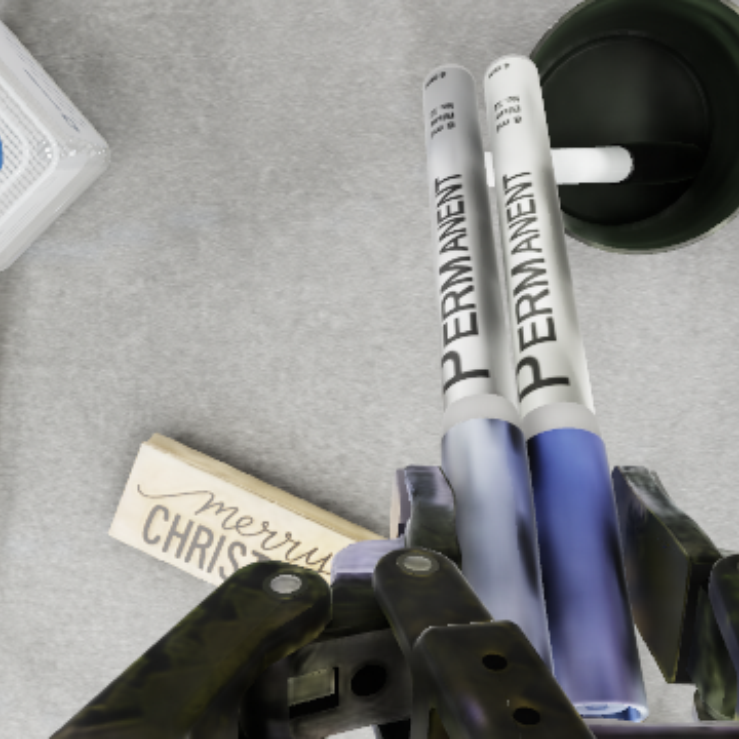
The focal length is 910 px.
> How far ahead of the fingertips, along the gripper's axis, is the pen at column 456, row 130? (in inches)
Approximately 2.9 in
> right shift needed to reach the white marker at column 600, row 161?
Yes
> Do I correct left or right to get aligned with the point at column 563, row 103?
Right
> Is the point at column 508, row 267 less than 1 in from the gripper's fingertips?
No
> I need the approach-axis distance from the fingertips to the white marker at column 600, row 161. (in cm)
Approximately 14.9 cm
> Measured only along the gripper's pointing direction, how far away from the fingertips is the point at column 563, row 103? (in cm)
Approximately 21.3 cm
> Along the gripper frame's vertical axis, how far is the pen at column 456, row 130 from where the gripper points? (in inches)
Up: 2.7 in
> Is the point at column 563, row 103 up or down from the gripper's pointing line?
Up
